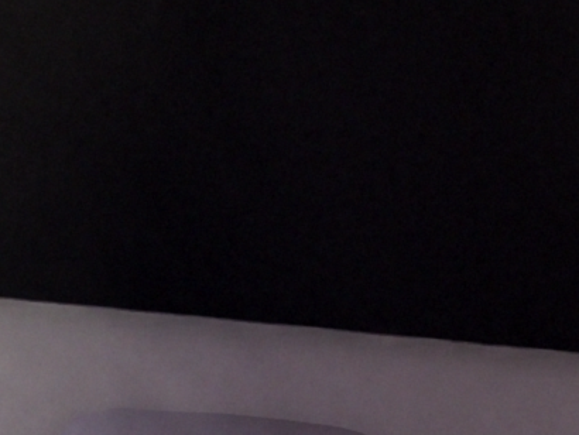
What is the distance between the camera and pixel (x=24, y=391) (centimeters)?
6.4 cm
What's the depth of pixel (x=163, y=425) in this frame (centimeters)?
6.3 cm
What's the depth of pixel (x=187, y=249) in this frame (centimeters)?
5.5 cm
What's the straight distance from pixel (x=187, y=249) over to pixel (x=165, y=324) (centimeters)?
0.7 cm
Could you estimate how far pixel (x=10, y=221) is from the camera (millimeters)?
56 mm
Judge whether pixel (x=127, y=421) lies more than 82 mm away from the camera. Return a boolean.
false
